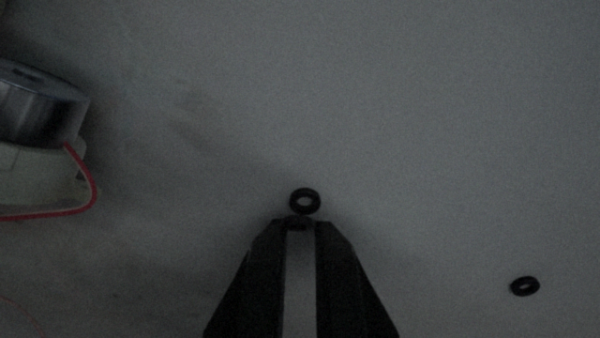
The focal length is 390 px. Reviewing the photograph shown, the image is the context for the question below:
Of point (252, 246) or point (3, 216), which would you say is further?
point (252, 246)

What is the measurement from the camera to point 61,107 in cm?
7.8

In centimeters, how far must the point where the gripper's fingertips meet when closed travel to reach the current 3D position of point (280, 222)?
0.7

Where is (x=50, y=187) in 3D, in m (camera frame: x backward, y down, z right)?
(-0.084, 0.004, -0.054)

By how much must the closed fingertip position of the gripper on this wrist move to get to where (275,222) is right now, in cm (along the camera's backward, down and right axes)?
(0.6, -0.1, -0.7)

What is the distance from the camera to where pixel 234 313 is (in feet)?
0.28

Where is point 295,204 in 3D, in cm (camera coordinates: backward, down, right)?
(-11.5, 1.0, -0.1)

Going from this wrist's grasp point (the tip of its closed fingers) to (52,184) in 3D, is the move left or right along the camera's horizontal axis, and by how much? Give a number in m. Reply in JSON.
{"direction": "left", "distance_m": 0.053}

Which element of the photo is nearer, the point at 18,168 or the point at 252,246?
the point at 18,168

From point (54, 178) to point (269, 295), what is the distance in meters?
0.05

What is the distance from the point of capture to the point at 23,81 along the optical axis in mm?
77

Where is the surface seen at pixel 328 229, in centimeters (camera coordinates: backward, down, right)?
(-11.0, 1.7, 0.8)

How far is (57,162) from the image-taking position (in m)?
0.08

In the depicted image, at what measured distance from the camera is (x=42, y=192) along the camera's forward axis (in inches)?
3.26

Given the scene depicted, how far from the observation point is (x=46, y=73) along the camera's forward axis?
0.09 meters

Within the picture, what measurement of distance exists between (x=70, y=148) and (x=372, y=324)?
7.5 centimetres

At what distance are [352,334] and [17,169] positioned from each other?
0.240 ft

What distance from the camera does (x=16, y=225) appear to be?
0.08 m

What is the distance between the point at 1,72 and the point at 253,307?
68mm

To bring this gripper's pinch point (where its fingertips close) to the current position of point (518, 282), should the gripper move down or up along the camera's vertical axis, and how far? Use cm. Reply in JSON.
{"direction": "down", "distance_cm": 2.3}

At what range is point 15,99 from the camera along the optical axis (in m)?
0.07

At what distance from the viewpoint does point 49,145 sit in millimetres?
80

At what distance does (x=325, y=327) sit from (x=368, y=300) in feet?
0.05
